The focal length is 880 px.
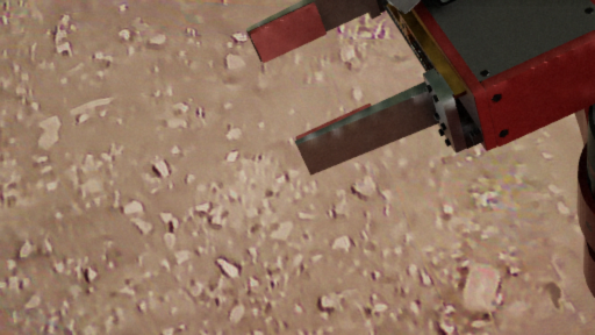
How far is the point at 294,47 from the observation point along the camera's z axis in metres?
0.522

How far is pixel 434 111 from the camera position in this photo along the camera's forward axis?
0.444 metres

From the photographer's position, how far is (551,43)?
0.416 meters

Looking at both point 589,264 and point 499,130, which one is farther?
point 589,264

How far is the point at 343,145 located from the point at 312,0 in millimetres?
106

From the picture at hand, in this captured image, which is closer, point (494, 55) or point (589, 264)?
point (494, 55)

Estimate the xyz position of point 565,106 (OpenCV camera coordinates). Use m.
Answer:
(0.132, -0.030, 0.435)

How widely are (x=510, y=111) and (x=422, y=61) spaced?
6.9 cm

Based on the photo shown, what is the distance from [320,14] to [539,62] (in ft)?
0.491

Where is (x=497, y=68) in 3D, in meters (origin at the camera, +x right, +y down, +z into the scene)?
(0.095, -0.047, 0.417)

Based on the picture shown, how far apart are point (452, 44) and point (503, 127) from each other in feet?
0.157

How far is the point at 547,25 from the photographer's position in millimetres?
425

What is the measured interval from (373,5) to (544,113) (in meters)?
0.136

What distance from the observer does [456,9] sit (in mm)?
452

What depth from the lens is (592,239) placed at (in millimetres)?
492

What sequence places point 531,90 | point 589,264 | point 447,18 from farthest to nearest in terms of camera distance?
point 589,264, point 447,18, point 531,90

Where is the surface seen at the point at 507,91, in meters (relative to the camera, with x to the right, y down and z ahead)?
(0.099, -0.036, 0.415)

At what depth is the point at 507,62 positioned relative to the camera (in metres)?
0.417

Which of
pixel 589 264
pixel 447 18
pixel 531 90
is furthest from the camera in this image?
pixel 589 264

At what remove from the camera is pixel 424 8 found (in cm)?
46.0

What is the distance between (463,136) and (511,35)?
5.4 cm

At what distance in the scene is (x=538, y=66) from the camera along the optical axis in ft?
1.347

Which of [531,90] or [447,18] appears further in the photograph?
[447,18]
